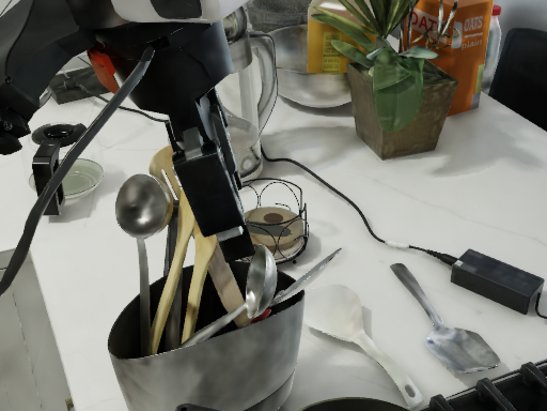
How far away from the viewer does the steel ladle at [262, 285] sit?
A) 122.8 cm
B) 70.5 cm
B
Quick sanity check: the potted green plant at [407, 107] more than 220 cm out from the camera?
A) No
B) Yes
A
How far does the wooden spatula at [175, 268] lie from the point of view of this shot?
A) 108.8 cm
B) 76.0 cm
B
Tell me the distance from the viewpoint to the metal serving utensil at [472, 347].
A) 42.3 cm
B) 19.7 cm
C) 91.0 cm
C
